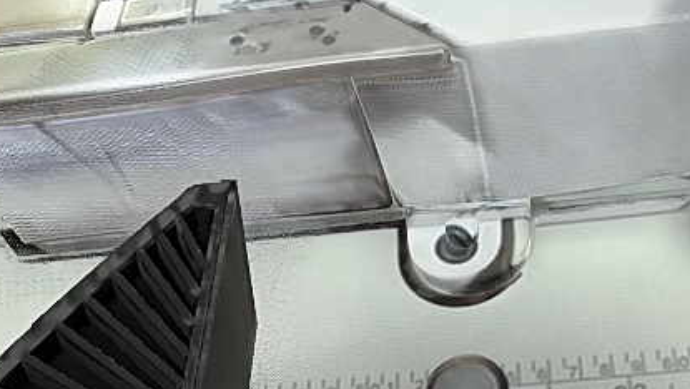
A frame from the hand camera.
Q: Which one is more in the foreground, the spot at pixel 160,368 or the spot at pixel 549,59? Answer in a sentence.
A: I'd say the spot at pixel 160,368.
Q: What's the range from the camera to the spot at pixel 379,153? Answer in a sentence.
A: It's about 0.377 metres away.
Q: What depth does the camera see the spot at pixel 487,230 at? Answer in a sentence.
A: The camera is 0.396 metres from the spot at pixel 487,230.
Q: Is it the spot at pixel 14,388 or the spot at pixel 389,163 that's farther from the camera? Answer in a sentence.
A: The spot at pixel 389,163 is deeper.
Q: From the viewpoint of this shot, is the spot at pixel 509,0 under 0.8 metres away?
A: yes
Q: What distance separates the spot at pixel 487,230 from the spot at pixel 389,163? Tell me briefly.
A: 0.044 metres or so.
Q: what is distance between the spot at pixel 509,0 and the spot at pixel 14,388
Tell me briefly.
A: About 0.245 metres apart.
